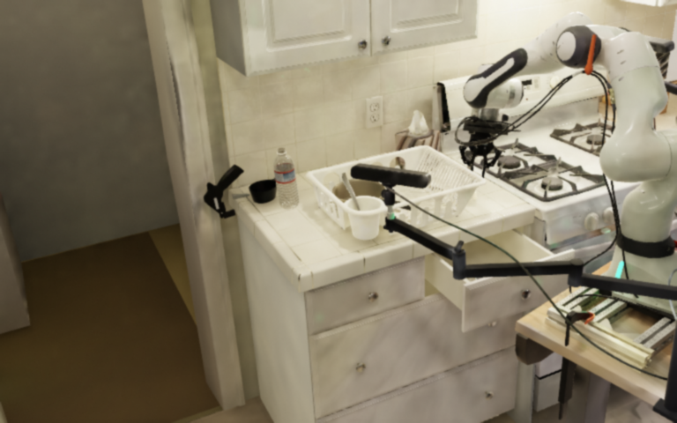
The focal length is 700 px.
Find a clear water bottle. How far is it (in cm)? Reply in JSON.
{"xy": [282, 180], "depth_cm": 214.1}
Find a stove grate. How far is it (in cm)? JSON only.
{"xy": [562, 164], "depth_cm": 241.6}
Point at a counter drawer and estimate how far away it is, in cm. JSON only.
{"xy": [349, 299], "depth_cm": 196.5}
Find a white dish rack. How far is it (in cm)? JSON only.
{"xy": [368, 211], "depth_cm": 190.7}
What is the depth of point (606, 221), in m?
2.200
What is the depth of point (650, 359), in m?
1.495
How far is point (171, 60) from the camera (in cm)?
209.4
